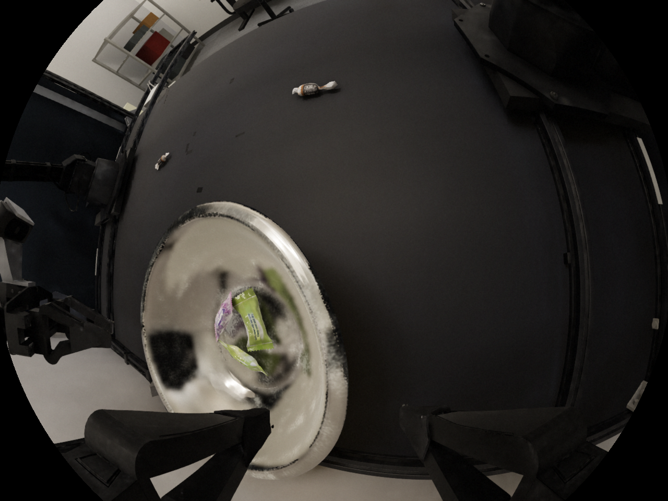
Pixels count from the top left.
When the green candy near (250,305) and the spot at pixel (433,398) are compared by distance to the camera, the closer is the spot at pixel (433,398).
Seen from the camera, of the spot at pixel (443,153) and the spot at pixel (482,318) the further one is the spot at pixel (443,153).
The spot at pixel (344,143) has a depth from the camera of 224 millimeters.
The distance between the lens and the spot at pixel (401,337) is 182 millimeters.
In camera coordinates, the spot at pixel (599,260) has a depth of 118 millimeters.
